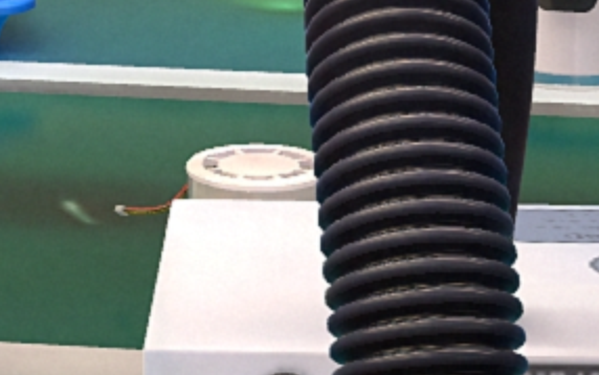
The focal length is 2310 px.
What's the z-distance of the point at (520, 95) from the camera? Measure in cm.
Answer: 56.0 centimetres
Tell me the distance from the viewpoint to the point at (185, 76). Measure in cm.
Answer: 125.5 centimetres
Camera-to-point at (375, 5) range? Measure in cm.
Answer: 34.0 centimetres
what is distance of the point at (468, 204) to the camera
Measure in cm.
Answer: 32.6 centimetres
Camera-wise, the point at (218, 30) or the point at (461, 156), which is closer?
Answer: the point at (461, 156)
